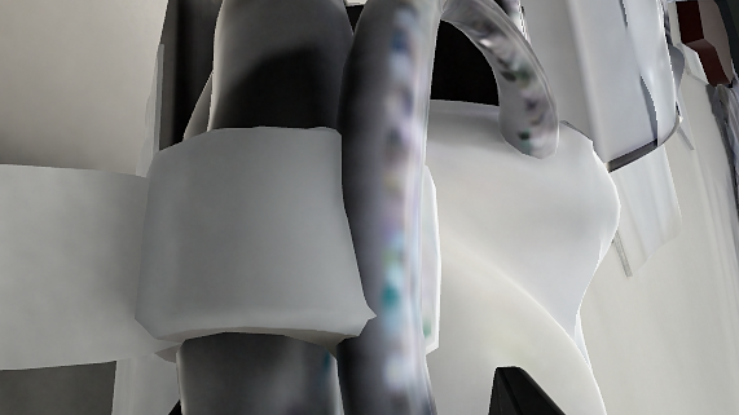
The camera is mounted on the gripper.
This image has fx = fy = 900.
Q: Please compute the straight-line distance between the spot at pixel column 131, row 371 and the crumpled plastic bags near column 731, row 111. (in mm)
A: approx. 1937 mm
Q: Distance from camera to the crumpled plastic bags near column 731, row 111: does it exceed 940 mm?
A: yes
Q: Estimate the distance from the camera to the spot at pixel column 681, row 168. (in mm)
A: approx. 1381 mm
Q: Estimate depth: the spot at pixel column 302, row 331. (in mm)
A: approx. 79 mm
Q: Which is closer to where the photo was taken from, the spot at pixel column 192, row 61 or the spot at pixel column 49, row 211?
A: the spot at pixel column 49, row 211
Q: how far apart the spot at pixel column 49, row 211 and the spot at pixel column 559, row 202
(in mm)
A: approx. 107 mm
